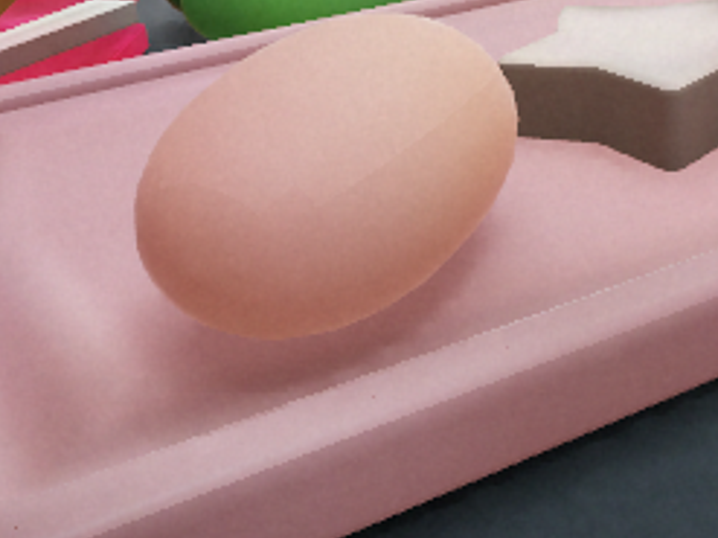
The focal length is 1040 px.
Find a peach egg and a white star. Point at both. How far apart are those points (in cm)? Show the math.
Peach egg: pixel (283, 164), depth ≈ 10.1 cm
White star: pixel (635, 62), depth ≈ 16.0 cm
Offset across the image ≈ 4.5 cm
Depth offset = 16.0 − 10.1 = 5.9 cm
Total distance = √(offset across the image² + depth offset²) = √(4.5² + 5.9²) = 7.4 cm
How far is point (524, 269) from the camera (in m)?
0.130
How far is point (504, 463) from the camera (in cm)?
10.7
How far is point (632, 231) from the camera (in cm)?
13.7
